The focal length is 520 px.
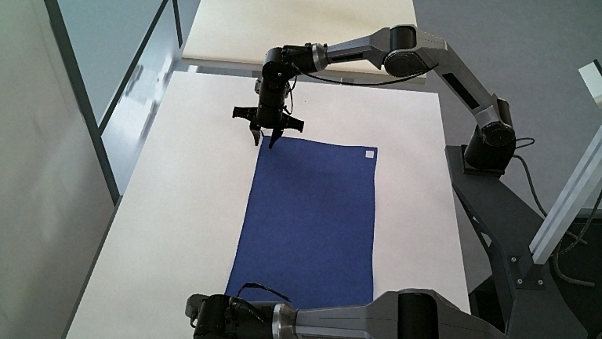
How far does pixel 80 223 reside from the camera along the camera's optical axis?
5.739 feet

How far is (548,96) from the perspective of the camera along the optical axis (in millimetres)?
2676

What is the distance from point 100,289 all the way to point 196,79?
0.650 metres

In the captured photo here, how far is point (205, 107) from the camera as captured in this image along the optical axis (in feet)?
4.428

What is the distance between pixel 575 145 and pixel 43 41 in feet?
7.357

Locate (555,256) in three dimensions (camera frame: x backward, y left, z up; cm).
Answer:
(-98.7, -48.1, -16.4)

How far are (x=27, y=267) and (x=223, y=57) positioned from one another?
0.795 metres

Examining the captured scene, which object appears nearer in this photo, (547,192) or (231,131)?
(231,131)

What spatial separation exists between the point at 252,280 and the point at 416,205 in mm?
406

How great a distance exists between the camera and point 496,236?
1.095 meters

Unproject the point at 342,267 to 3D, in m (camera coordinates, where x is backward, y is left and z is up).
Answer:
(-1.046, -0.084, -0.196)

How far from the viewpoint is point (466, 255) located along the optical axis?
6.527 ft

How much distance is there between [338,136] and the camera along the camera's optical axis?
1.302m

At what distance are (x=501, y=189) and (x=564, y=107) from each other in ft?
5.625

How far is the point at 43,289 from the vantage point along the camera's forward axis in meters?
1.541

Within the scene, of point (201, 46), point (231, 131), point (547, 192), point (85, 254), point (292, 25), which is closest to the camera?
point (231, 131)

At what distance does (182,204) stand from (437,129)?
0.667 m

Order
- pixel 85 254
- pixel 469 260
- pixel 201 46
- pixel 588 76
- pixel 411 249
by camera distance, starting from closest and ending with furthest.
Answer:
pixel 588 76, pixel 411 249, pixel 201 46, pixel 85 254, pixel 469 260

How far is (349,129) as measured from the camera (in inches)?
51.96

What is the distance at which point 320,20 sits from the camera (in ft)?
5.432

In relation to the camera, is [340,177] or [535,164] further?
[535,164]

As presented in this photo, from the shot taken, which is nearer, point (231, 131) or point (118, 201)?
point (231, 131)

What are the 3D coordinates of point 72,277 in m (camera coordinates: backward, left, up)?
(-1.729, 0.757, -0.357)
